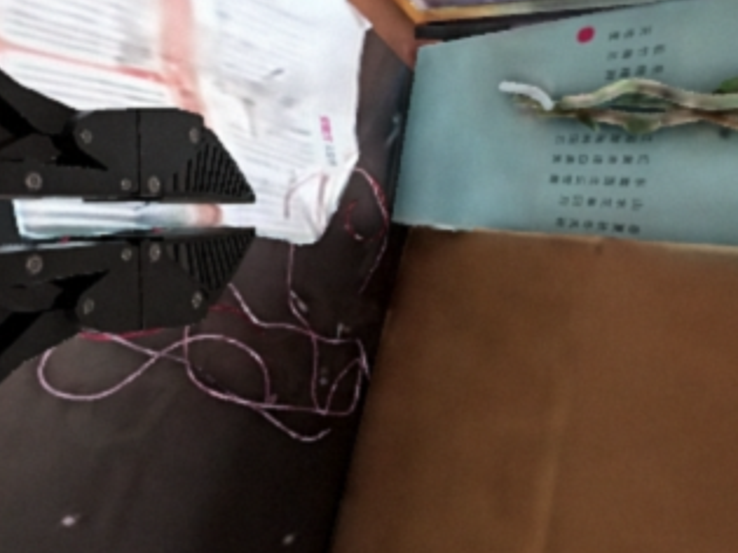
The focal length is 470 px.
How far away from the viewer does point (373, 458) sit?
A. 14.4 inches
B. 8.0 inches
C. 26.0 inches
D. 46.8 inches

A

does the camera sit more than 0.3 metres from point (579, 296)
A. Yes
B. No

B

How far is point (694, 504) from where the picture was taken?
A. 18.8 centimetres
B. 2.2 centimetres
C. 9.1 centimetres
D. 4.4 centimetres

A

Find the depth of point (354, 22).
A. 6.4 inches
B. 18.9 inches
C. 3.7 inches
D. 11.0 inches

D

